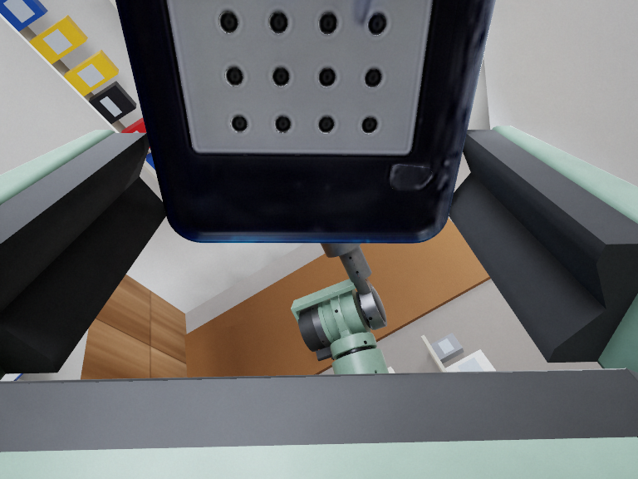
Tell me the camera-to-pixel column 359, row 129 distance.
Roughly 9 centimeters.

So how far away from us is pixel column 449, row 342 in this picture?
Its depth is about 185 centimeters.

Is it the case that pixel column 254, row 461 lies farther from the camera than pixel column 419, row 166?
No.

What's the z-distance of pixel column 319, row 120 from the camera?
I'd say 8 centimeters.

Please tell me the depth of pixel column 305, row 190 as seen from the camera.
9 centimeters.

